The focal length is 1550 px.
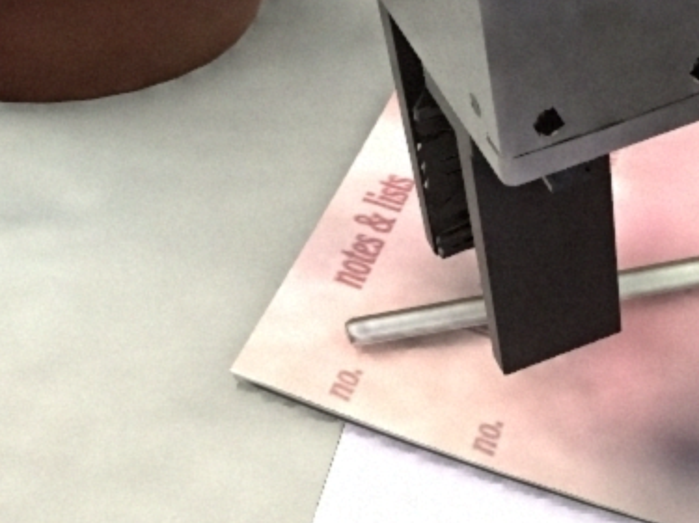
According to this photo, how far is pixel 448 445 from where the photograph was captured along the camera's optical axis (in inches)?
13.32

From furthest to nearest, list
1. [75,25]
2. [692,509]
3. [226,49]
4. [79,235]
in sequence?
[226,49]
[75,25]
[79,235]
[692,509]

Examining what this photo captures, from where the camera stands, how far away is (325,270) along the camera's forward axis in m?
0.381

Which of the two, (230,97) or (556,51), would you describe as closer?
(556,51)

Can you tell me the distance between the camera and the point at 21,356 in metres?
0.358

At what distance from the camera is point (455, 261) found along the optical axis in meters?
0.386

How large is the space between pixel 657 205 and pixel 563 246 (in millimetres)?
98

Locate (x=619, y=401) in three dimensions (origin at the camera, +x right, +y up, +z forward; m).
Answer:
(0.062, -0.032, 0.352)

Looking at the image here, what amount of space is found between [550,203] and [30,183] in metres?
0.158

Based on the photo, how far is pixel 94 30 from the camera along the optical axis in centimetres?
42.5

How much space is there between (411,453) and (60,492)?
7.5 cm

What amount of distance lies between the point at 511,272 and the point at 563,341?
2.8 centimetres

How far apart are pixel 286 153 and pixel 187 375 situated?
9.2cm

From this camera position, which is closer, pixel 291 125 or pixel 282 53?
pixel 291 125

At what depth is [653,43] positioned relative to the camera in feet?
0.764

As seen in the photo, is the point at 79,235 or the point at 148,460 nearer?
the point at 148,460

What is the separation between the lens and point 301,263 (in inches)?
15.06

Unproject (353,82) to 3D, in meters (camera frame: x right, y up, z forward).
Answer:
(0.001, 0.053, 0.456)

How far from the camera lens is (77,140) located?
16.71 inches

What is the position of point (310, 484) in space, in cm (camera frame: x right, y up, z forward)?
(-0.8, -4.8, 33.2)

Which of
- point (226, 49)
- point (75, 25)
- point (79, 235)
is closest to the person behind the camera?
point (79, 235)

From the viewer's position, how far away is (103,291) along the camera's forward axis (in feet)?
1.236
